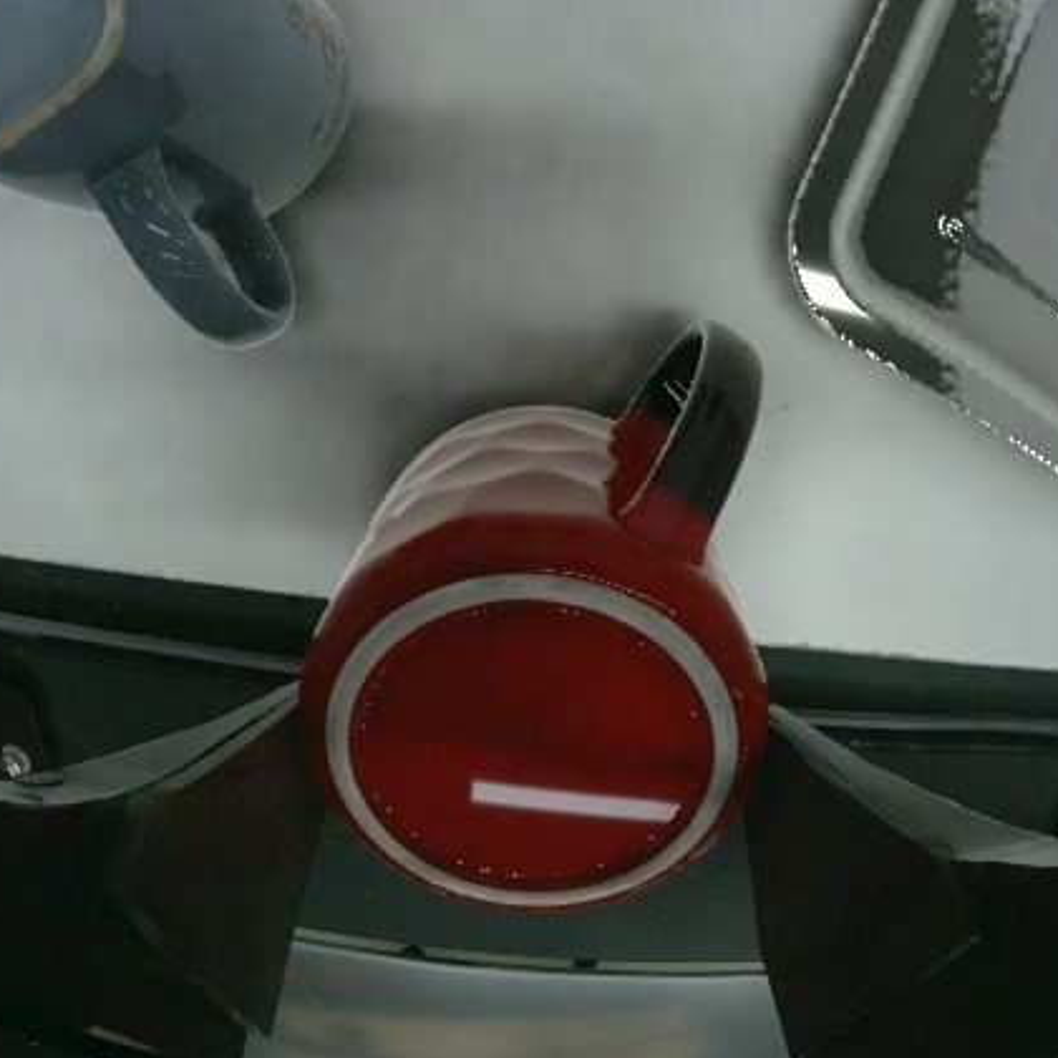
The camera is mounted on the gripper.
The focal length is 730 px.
**How wide does the hand have to open to take the red mug at <494, 724>? Report lengths in centimetres. Format: JSON**
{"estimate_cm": 7}

**Give me the depth of the red mug at <494, 724>. Report lengths in centimetres. Format: JSON**
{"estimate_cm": 12}

